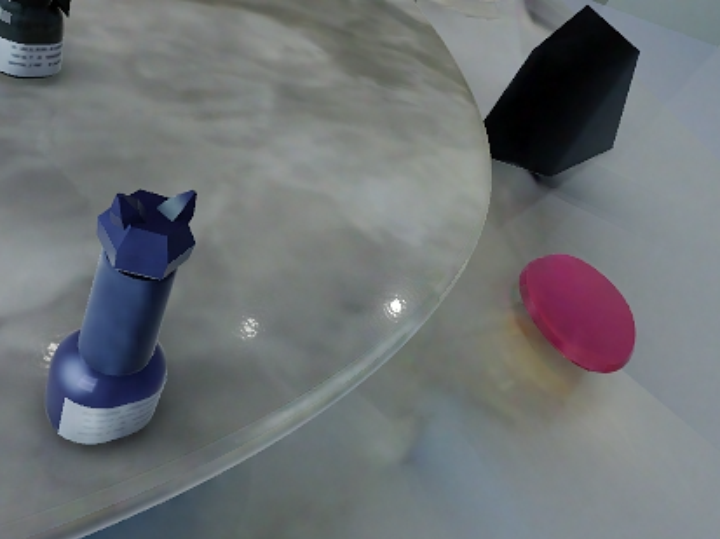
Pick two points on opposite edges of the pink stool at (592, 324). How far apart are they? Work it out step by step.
Actual size ≈ 19.3 cm
Edges: (530, 262), (629, 361)
Size in the image = √((629 − 530)² + (361 − 262)²) = 140 px
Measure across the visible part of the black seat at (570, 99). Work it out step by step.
Actual size ≈ 35.4 cm
Edges: (524, 168), (618, 31)
Size in the image = √((618 − 524)² + (168 − 31)²) = 166 px
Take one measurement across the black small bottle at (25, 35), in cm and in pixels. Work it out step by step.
Actual size ≈ 3.1 cm
Edges: (25, 5), (25, 78)
Size in the image = 78 − 5 = 73 px
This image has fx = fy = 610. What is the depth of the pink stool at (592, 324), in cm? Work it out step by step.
Distance from the camera = focal length × actual size / size in the image = 610 × 19.3 / 140 = 84.1 cm
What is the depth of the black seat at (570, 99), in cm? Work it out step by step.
Distance from the camera = focal length × actual size / size in the image = 610 × 35.4 / 166 = 130.1 cm
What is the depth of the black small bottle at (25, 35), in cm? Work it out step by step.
Distance from the camera = focal length × actual size / size in the image = 610 × 3.1 / 73 = 25.9 cm
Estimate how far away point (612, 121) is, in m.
1.477
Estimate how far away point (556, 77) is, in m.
1.260
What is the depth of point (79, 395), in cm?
17.6
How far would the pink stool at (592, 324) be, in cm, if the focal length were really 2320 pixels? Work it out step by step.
Distance from the camera = focal length × actual size / size in the image = 2320 × 19.3 / 140 = 319.8 cm
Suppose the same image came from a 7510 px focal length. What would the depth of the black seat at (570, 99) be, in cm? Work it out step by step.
Distance from the camera = focal length × actual size / size in the image = 7510 × 35.4 / 166 = 1601.5 cm
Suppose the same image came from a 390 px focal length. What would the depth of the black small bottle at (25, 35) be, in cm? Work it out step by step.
Distance from the camera = focal length × actual size / size in the image = 390 × 3.1 / 73 = 16.6 cm
